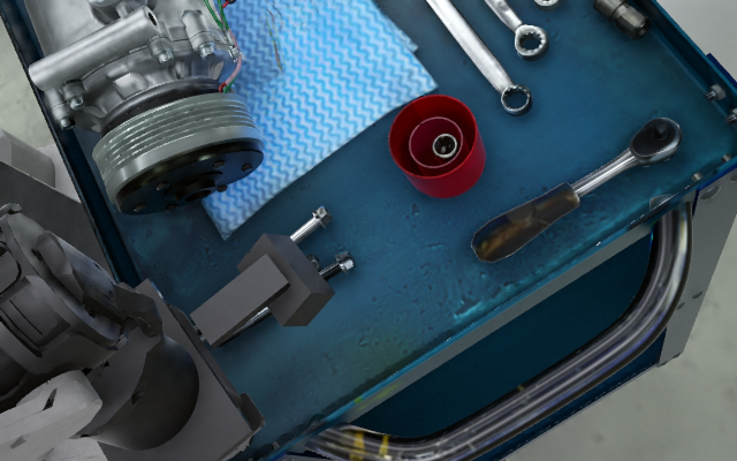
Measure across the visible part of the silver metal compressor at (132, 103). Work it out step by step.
True size ≈ 12.0 cm
Edges: (50, 109), (242, 97)
Size in the image = √((242 - 50)² + (109 - 97)²) = 192 px
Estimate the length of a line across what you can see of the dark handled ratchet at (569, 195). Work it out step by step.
True size ≈ 14.2 cm
Edges: (476, 254), (679, 127)
Size in the image = √((679 - 476)² + (254 - 127)²) = 239 px
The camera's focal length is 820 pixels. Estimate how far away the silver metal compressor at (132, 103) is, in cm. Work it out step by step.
Distance from the camera = focal length × true size / size in the image = 820 × 12.0 / 192 = 51.2 cm
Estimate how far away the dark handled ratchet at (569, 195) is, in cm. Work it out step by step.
Distance from the camera = focal length × true size / size in the image = 820 × 14.2 / 239 = 48.7 cm
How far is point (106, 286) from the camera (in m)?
0.312
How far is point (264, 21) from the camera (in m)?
0.617
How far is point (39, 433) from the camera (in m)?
0.275
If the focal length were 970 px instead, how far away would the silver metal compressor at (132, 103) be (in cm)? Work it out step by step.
Distance from the camera = focal length × true size / size in the image = 970 × 12.0 / 192 = 60.6 cm
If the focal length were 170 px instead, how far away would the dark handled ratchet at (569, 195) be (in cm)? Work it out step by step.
Distance from the camera = focal length × true size / size in the image = 170 × 14.2 / 239 = 10.1 cm
